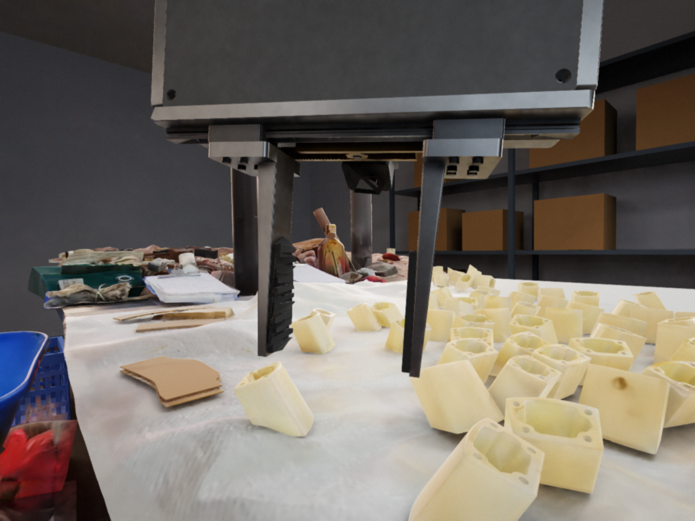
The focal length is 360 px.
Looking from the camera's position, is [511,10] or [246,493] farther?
[246,493]

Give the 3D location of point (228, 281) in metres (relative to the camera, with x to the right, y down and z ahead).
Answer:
(-0.302, 0.054, 0.915)

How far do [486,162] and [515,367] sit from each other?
13.7 cm

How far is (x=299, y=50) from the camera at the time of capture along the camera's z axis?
13.4cm

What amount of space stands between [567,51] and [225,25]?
123 millimetres

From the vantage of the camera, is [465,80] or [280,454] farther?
[280,454]

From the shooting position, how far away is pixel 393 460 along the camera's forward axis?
7.17 inches

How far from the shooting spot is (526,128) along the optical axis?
0.410 feet

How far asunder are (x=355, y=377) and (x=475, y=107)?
23.5cm

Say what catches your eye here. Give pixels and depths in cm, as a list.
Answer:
- flat tan scraps [171, 376]: 29.0 cm
- white papers [205, 290]: 75.7 cm

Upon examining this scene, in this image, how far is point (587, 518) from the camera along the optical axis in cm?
14.2

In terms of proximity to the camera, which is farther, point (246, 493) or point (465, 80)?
point (246, 493)

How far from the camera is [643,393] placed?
0.630 feet

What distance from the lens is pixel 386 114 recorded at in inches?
5.03

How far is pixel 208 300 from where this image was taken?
2.424 feet

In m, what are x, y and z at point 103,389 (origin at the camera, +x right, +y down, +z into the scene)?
(-0.193, 0.102, 0.286)

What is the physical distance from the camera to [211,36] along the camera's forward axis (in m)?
0.14

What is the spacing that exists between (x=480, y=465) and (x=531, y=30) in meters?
0.14
